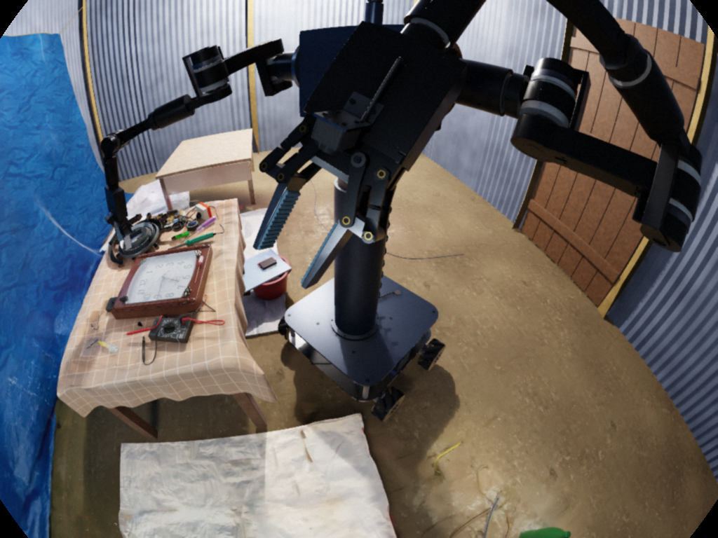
### whats closer to the camera the surface at (508, 422) or the brown square wall clock at (153, 289)
The brown square wall clock at (153, 289).

### camera distance: the surface at (377, 358) less than the black digital multimeter at (175, 328)? Write 1 for yes and 0 for no.
0

### Please tell me the depth of the clear plastic bag at (92, 348) as seen from the camera.
59.6 cm.

### Which object has the greater depth, the surface at (387, 71) or the surface at (538, 314)?
The surface at (538, 314).

### The surface at (77, 346) nearer to the lens than the surface at (296, 239)? Write 1 for yes and 0 for no.
1

### From the camera, how far is the surface at (371, 256)?
83.3 cm.

### Quick check: how far is the surface at (296, 239) from the brown square wall clock at (153, 289)?
128.6 cm.

